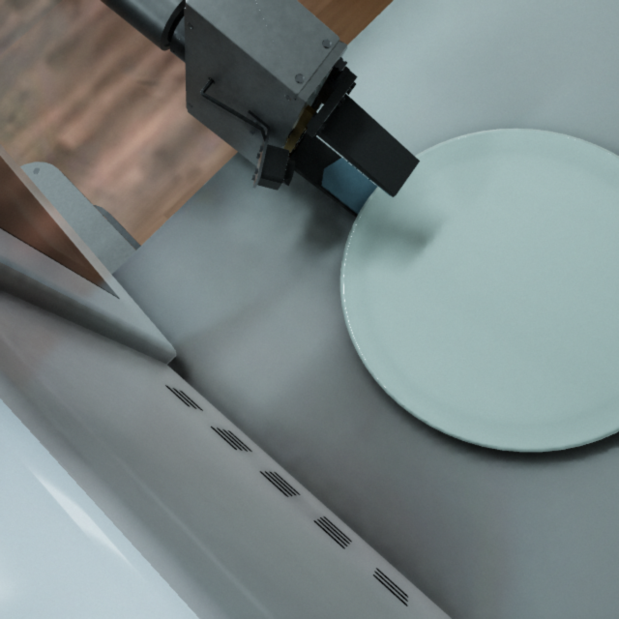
**Question:** Is the separation between the spot at pixel column 568, row 279 and the camera under 70 cm?
**Answer:** yes

**Question:** Is the separation between the spot at pixel column 101, row 579 and the camera under 18 cm?
**Answer:** yes

**Question:** Is the separation between the spot at pixel column 332, row 160 and the camera under 30 cm?
**Answer:** no

**Question:** Is the separation between the spot at pixel column 389, row 599 and the camera under 10 cm?
**Answer:** no

